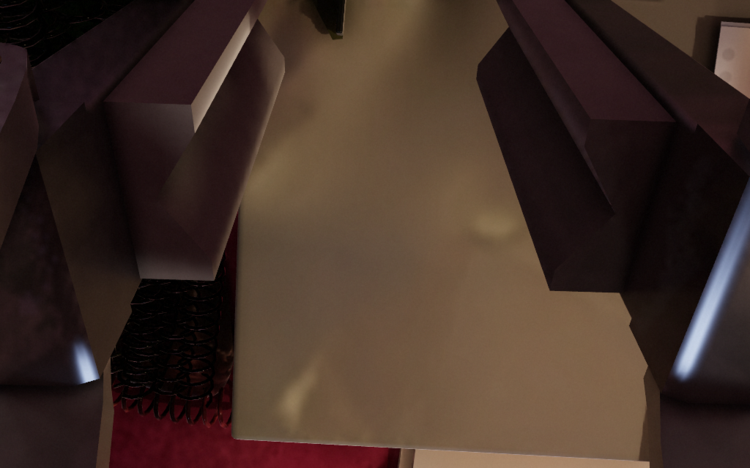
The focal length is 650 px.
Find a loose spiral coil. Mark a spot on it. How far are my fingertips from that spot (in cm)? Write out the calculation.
Where the fingertips would meet: at (383, 20), depth ~ 11.2 cm
Loose spiral coil: at (203, 314), depth ~ 22.5 cm
Forward = object depth - fingertip depth = 22.5 - 11.2 = 11.3 cm
Right of the fingertips ~ -6.1 cm
Down from the fingertips ~ 6.5 cm
Straight-line distance = sqrt(forward**2 + right**2 + down**2) = sqrt(11.3**2 + (-6.1)**2 + 6.5**2) = 14.4 cm
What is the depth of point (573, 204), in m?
0.069
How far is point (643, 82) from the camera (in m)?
0.064
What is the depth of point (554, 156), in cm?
7.7
